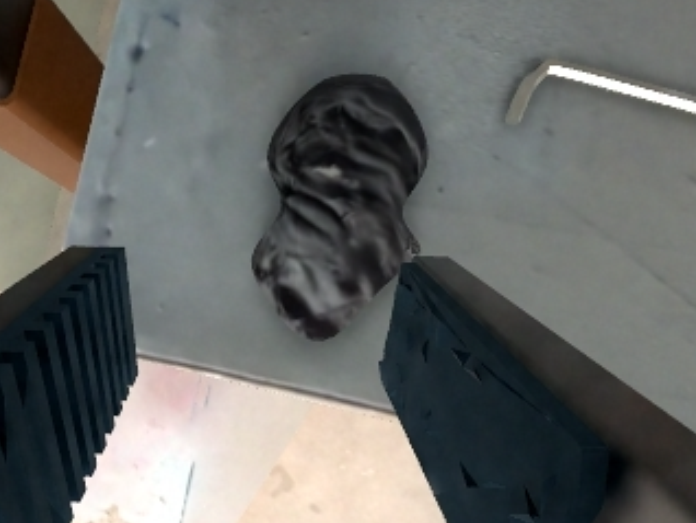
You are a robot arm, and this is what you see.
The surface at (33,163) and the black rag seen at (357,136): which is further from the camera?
the surface at (33,163)
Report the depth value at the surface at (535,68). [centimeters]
25.4 centimeters
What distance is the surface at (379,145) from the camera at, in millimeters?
218 millimeters
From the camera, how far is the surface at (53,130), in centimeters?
44.1 centimeters
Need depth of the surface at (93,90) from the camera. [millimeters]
507 millimeters
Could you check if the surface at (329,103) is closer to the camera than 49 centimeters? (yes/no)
yes
